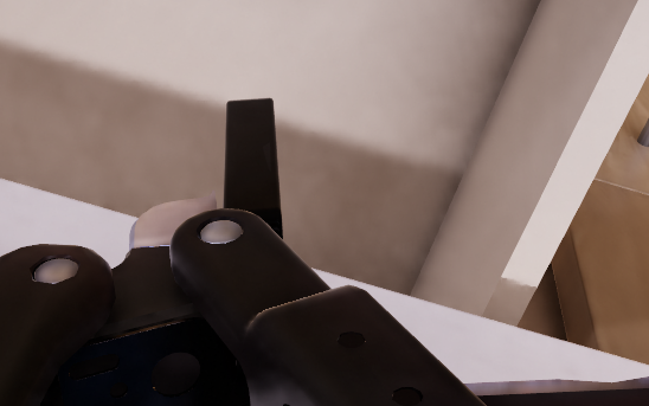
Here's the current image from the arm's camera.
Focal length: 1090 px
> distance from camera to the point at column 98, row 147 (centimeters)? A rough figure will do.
45 centimeters
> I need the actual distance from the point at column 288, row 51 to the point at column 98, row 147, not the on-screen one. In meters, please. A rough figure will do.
0.09 meters
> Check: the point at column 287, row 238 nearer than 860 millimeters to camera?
yes
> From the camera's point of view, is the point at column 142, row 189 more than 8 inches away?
yes
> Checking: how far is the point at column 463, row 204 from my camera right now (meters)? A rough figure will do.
0.43 meters
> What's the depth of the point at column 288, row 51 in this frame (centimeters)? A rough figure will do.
42 centimeters
